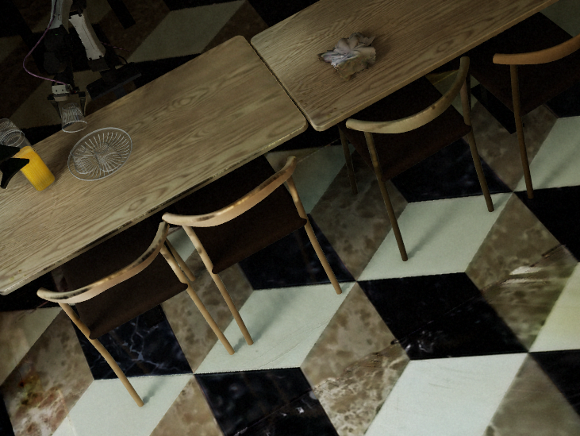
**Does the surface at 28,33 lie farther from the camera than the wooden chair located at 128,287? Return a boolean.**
True

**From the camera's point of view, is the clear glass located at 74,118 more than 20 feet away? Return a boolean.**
False

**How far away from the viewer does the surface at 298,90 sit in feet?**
10.9

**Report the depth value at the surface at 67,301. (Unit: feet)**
10.0

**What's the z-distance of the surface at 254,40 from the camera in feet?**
11.7

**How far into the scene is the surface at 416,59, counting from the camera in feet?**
10.8

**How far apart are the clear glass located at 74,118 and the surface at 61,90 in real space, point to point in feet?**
0.5

